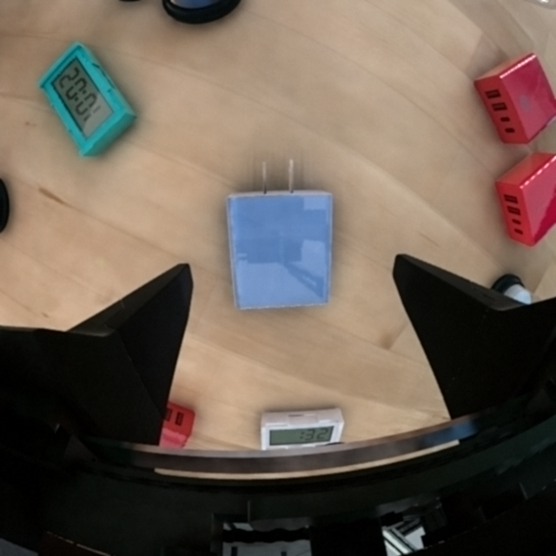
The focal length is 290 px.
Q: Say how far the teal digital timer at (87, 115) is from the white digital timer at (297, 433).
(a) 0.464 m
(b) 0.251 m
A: b
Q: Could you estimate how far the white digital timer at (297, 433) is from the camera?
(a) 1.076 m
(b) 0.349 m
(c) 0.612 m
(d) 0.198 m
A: d
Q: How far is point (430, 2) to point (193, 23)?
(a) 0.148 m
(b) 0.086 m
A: a
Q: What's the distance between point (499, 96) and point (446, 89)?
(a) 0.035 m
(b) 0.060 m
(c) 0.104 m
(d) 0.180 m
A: a
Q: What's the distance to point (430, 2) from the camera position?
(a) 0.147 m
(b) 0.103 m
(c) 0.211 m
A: b
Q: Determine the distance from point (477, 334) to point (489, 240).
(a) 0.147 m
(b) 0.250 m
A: a
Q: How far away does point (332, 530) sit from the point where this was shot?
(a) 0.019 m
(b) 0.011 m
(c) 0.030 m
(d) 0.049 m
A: c
